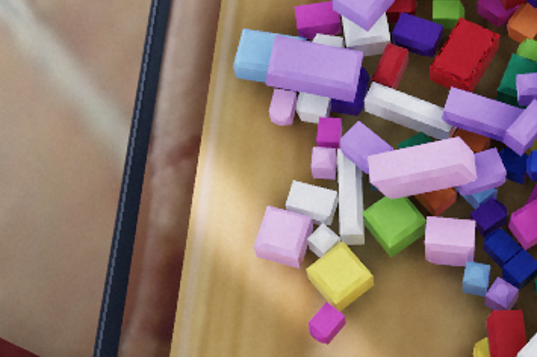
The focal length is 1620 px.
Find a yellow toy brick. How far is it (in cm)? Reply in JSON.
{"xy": [353, 282], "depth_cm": 55.0}
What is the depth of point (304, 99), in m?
0.59
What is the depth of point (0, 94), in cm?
118.2
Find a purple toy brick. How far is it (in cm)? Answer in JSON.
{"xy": [336, 77], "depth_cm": 57.9}
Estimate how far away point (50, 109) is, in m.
1.17
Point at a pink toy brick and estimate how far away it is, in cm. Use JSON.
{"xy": [401, 174], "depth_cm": 54.6}
